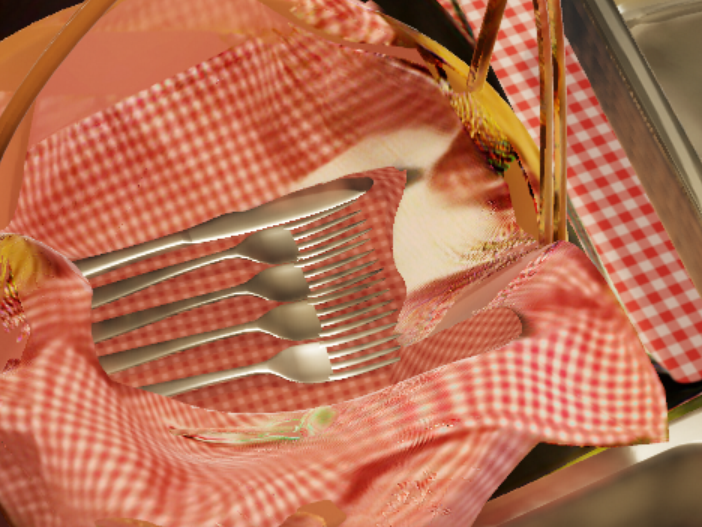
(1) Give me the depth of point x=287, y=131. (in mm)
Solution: About 1074 mm.
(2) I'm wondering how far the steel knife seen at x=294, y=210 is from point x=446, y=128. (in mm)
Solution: About 91 mm.
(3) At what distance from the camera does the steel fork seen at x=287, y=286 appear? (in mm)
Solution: About 1044 mm.
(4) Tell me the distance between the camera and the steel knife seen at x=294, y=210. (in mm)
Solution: About 1071 mm.
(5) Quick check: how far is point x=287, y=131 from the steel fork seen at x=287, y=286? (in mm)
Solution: About 85 mm.
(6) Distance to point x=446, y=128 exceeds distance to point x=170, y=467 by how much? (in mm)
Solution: About 142 mm.
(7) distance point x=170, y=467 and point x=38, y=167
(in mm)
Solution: About 212 mm.
